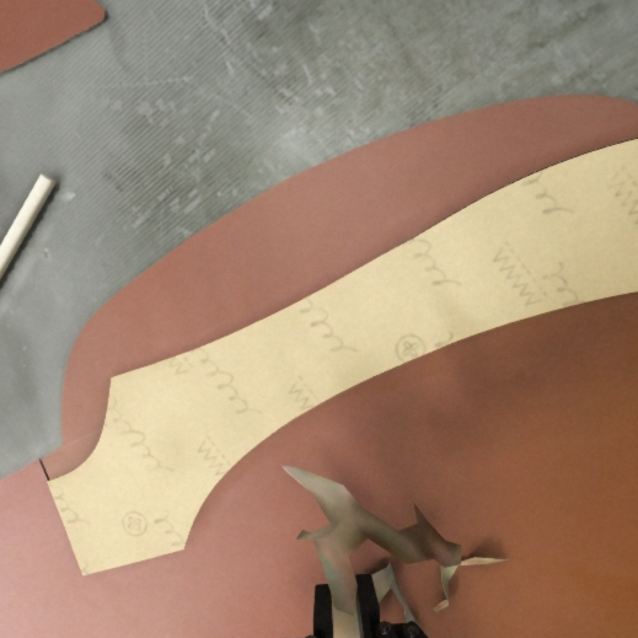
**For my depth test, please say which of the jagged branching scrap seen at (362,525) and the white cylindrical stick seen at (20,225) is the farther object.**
the white cylindrical stick

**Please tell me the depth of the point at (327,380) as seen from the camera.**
21.1 cm

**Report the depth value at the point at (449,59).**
18.9 cm

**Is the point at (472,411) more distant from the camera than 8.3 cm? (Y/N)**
Y

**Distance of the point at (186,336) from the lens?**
22.1 cm

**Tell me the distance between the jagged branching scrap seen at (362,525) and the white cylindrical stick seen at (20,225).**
25.6 cm

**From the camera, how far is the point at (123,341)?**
22.7 cm

